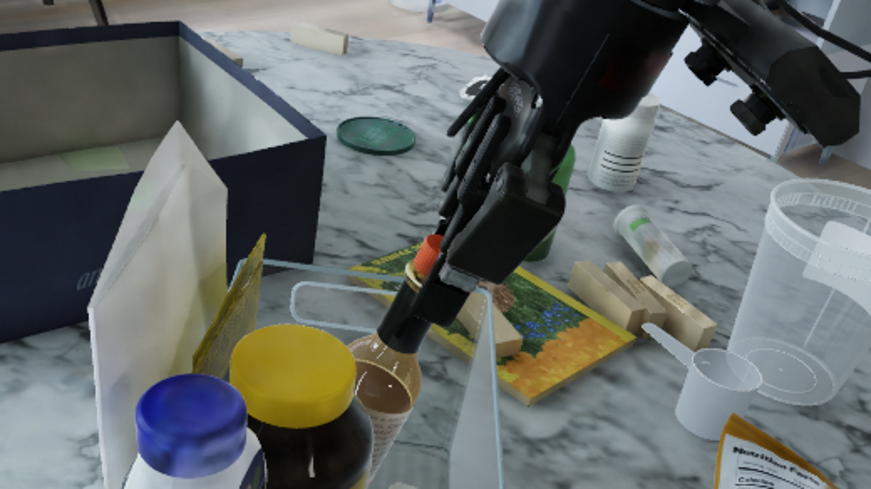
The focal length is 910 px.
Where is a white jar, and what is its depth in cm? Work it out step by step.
Pixel: (615, 149)
Endpoints: (596, 143), (642, 158)
Apparent size = sqrt((642 - 596)^2 + (158 - 143)^2) = 48 px
Physical size: about 4.8 cm
Depth = focal length * physical size / apparent size = 910 * 4.8 / 48 = 91.0 cm
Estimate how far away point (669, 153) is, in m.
1.03
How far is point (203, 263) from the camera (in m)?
0.46
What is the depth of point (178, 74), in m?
0.89
